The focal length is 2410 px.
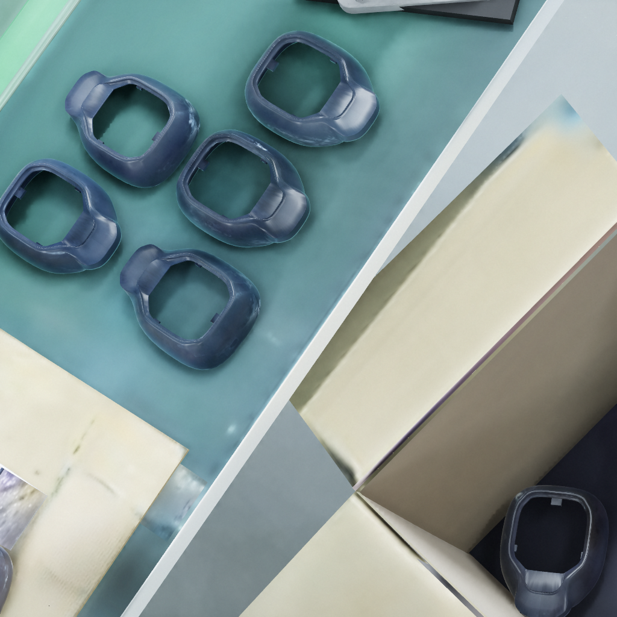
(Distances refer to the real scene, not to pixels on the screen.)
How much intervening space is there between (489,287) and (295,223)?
0.17 meters

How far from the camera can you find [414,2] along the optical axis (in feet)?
6.60

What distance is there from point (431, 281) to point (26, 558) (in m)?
0.40

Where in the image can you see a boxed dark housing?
[530,588]

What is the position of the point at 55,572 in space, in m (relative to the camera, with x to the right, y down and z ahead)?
(-0.205, 0.215, 1.959)

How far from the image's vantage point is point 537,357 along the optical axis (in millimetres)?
1939

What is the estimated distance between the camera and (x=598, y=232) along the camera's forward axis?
1886mm

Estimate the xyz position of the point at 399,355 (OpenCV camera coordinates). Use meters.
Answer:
(0.073, 0.038, 1.948)

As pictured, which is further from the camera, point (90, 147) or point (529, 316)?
point (90, 147)

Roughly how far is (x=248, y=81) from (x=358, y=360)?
255 mm

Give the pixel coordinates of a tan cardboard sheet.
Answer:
(91,437)

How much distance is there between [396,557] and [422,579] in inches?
1.10

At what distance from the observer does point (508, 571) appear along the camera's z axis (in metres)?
2.04

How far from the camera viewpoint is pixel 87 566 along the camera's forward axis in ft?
6.40

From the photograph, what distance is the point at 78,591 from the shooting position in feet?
6.39

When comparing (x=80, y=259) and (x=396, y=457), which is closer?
(x=396, y=457)

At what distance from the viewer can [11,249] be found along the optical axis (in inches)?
81.35

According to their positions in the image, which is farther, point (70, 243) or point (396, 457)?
point (70, 243)

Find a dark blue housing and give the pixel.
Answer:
(88,249)

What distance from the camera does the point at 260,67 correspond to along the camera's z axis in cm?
202.2
